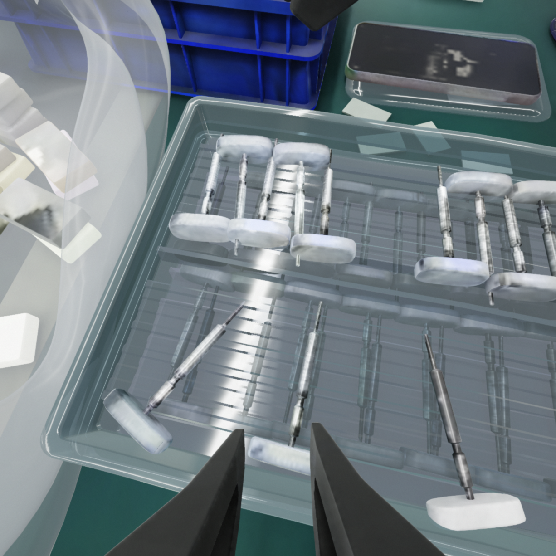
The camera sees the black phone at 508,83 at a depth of 282 mm.
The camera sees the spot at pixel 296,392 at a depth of 160 mm.
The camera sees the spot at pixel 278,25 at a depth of 231 mm.
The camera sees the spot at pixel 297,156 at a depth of 207 mm.
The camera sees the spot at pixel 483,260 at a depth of 184 mm.
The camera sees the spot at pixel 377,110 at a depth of 285 mm.
